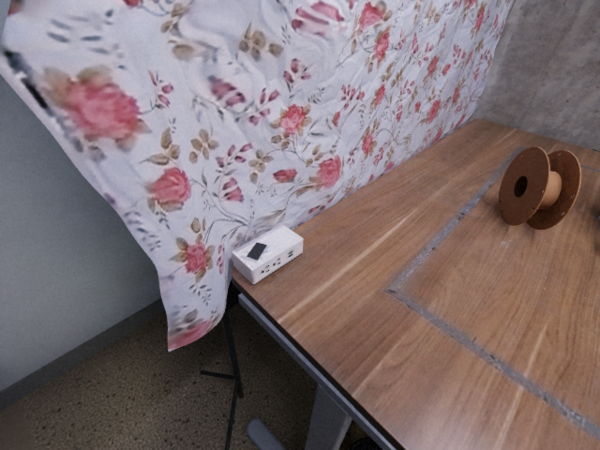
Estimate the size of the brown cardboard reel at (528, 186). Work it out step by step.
Actual size ≈ 19.5 cm
Edges: (501, 182), (578, 194)
Size in pixels = sqrt((578 - 501)^2 + (194 - 182)^2) = 78 px
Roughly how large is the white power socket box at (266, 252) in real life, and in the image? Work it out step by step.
Actual size ≈ 14.6 cm
Edges: (239, 270), (297, 233)
Size in pixels = sqrt((297 - 239)^2 + (270 - 233)^2) = 69 px
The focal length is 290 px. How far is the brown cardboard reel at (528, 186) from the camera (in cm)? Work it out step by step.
Depth = focal length * actual size / size in pixels = 290 * 19.5 / 78 = 72.5 cm
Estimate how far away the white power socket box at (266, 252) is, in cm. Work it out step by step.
Depth = focal length * actual size / size in pixels = 290 * 14.6 / 69 = 61.4 cm
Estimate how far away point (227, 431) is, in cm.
111.7
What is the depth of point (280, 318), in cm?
53.4
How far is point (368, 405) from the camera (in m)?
0.43
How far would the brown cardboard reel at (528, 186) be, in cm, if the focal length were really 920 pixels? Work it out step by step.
Depth = focal length * actual size / size in pixels = 920 * 19.5 / 78 = 230.0 cm
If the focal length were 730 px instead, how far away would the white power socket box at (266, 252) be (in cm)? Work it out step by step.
Depth = focal length * actual size / size in pixels = 730 * 14.6 / 69 = 154.5 cm
